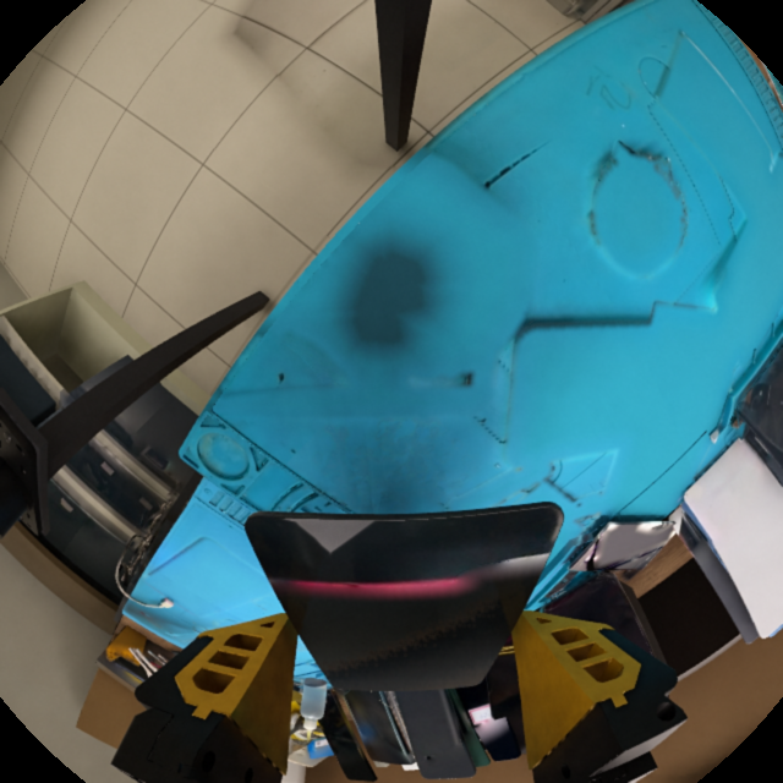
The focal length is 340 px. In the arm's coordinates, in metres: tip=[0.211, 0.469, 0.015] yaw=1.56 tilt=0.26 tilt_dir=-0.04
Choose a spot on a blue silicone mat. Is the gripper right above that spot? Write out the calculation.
Blue silicone mat: pixel (638, 203)
Spot straight below the gripper: (402, 489)
Gap right in the picture ≈ 0.109 m
Gap up in the picture ≈ 0.157 m
Picture right, in the arm's axes = (cos(yaw), sin(yaw)) = (cos(1.56), sin(1.56)) = (0.011, 1.000)
Picture up, in the arm's axes = (-sin(yaw), cos(yaw)) = (-1.000, 0.011)
Move = gap right × picture right + gap up × picture up = 0.109 × (0.011, 1.000) + 0.157 × (-1.000, 0.011) = (-0.156, 0.111) m
Target = tip + move = (0.211, 0.469) + (-0.156, 0.111) = (0.055, 0.580) m
Length of the move = √((-0.156)² + 0.111²) = 0.191 m
Lined up (within 0.02 m)? 0.191 ≥ 0.02, so no
